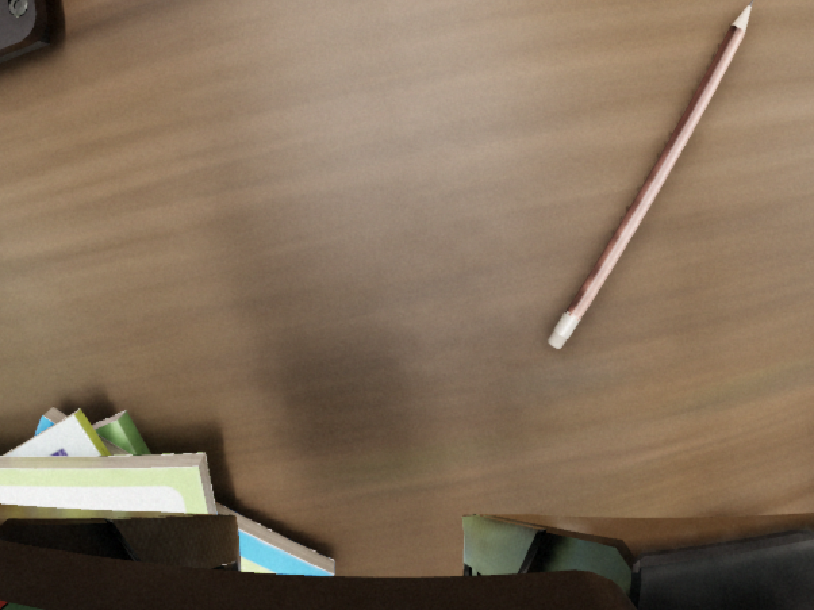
the pink pencil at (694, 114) in-plane end effector correction = Right by 0.136 m, up by 0.120 m.
EE-frame delta to the point at (99, 321) = Left by 0.128 m, up by 0.030 m, forward by 0.163 m.
fingertip-to-yellow book at (64, 436) distance = 0.191 m.
forward reach from the gripper tips to the pink pencil = 0.142 m.
